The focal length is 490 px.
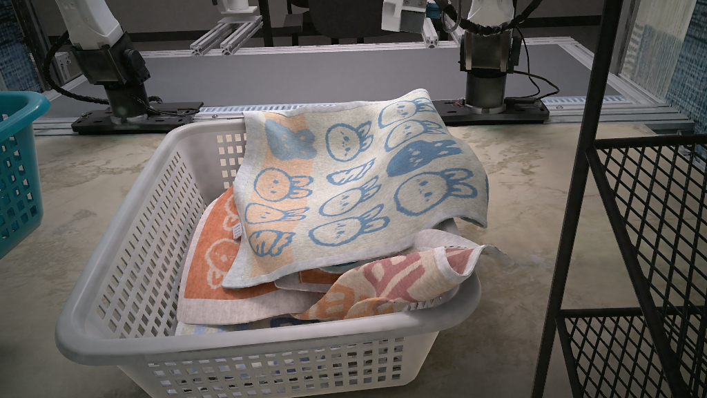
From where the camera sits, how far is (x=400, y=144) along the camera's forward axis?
18.59 inches

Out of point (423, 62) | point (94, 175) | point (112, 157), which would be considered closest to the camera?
point (94, 175)

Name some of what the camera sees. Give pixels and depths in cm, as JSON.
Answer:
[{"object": "rabbit pattern towel", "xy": [353, 171], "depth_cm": 52.1}, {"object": "white plastic basket", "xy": [196, 147], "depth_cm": 56.0}, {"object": "black wire mesh rack", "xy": [598, 73], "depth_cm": 14.4}]

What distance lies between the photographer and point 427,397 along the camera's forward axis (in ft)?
1.177

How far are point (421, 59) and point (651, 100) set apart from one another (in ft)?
1.599

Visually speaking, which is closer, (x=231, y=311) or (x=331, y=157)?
(x=231, y=311)

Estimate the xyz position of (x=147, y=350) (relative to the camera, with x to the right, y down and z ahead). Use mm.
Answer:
(-114, 84, 270)

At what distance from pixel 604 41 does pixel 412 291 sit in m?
0.180

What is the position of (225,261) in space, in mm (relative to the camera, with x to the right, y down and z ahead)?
(-120, 59, 459)

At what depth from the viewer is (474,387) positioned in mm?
364

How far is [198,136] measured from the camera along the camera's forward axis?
1.832ft

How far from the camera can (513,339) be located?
0.402 metres

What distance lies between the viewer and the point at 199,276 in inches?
17.31

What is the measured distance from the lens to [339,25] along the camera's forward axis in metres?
2.199

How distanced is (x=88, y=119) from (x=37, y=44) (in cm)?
32.6

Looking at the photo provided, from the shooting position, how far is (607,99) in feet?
2.843

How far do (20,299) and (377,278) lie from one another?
0.377 meters

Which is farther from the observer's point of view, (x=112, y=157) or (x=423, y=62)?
(x=423, y=62)
